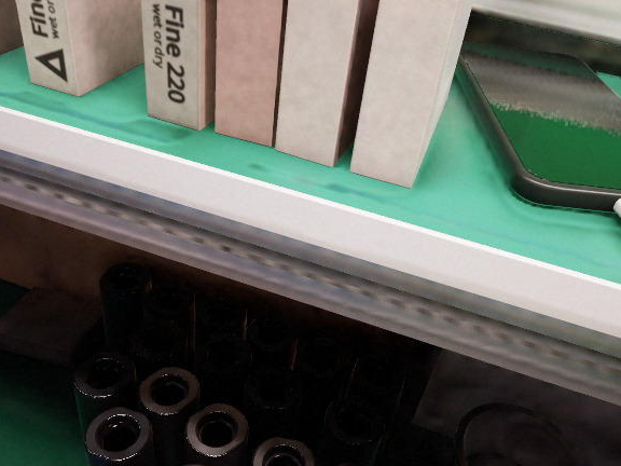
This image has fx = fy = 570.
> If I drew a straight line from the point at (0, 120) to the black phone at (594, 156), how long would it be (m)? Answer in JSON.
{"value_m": 0.232}
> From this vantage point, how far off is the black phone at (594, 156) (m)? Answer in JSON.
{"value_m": 0.224}
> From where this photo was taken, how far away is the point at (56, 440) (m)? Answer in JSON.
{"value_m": 0.530}
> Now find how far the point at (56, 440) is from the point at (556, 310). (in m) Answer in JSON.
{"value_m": 0.493}
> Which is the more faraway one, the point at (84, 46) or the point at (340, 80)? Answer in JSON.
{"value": "point at (84, 46)"}
